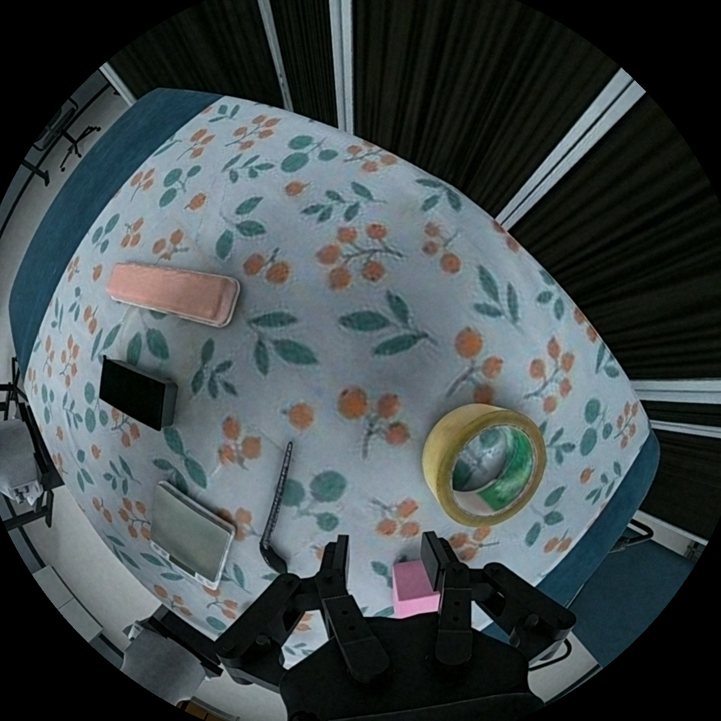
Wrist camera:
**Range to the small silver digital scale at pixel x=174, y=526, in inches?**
8.4 inches

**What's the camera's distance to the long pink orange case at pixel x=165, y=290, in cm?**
22.1 centimeters

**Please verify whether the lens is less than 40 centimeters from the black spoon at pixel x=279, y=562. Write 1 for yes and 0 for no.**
1

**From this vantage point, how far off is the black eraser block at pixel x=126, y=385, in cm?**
21.1 centimeters

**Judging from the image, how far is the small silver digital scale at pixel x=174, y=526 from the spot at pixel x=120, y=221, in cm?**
42.2 centimeters

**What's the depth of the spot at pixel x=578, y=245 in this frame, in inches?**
16.5 inches

